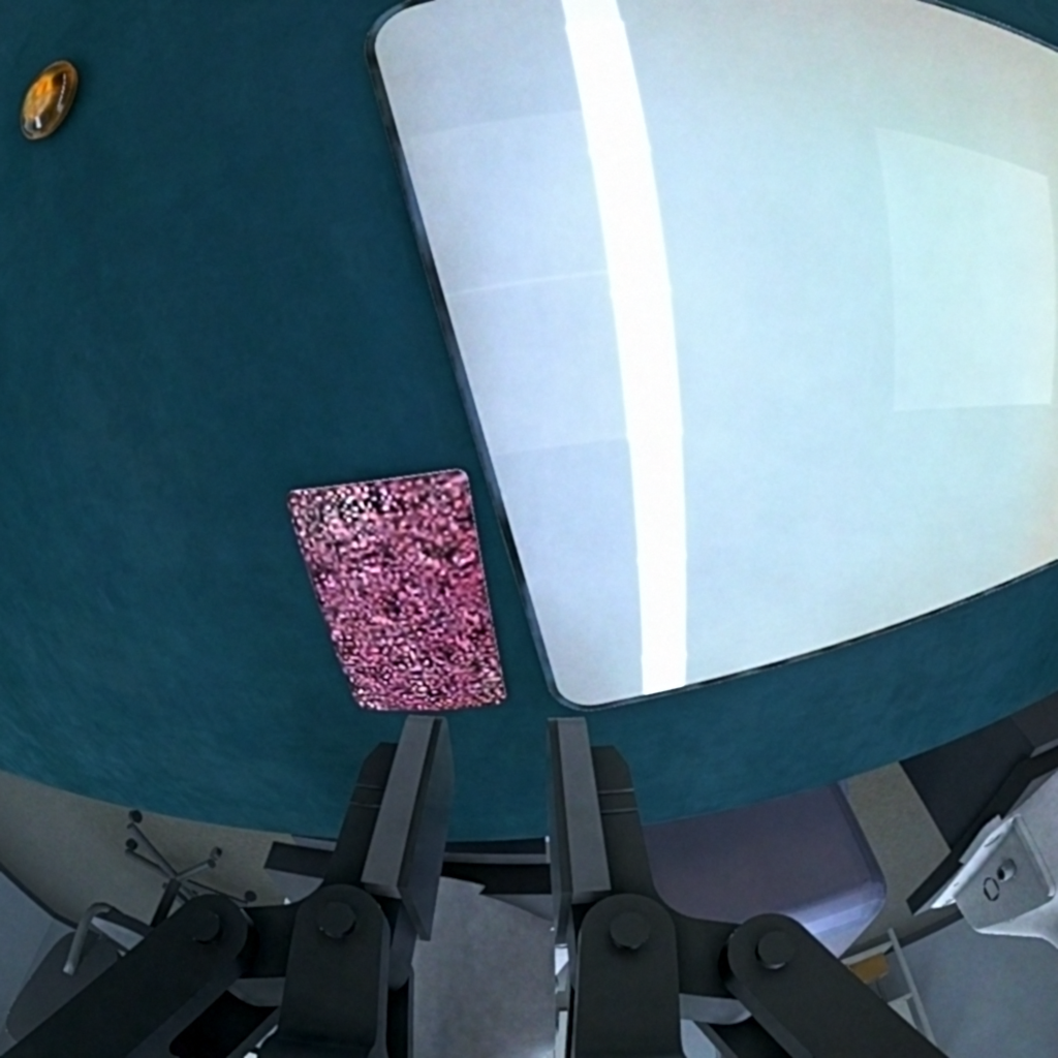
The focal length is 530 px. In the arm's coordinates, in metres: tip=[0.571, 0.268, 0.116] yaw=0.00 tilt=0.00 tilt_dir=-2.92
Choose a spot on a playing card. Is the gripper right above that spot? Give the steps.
Playing card: pixel (352, 538)
Where the gripper would land: (510, 572)
Error right in the picture ~ -0.047 m
Error up in the picture ~ 0.013 m
Picture right, in the arm's axes = (cos(yaw), sin(yaw)) = (cos(0.00), sin(0.00)) = (1.000, 0.000)
Picture up, in the arm's axes = (-sin(yaw), cos(yaw)) = (0.000, 1.000)
Move = error right * picture right + error up * picture up = -0.047 * (1.000, 0.000) + 0.013 * (0.000, 1.000) = (-0.047, 0.013) m
New position = tip + move = (0.571, 0.268) + (-0.047, 0.013) = (0.524, 0.281) m
Length of the move = sqrt((-0.047)**2 + 0.013**2) = 0.049 m
Lined up (within 0.02 m)? 0.049 >= 0.02, so no
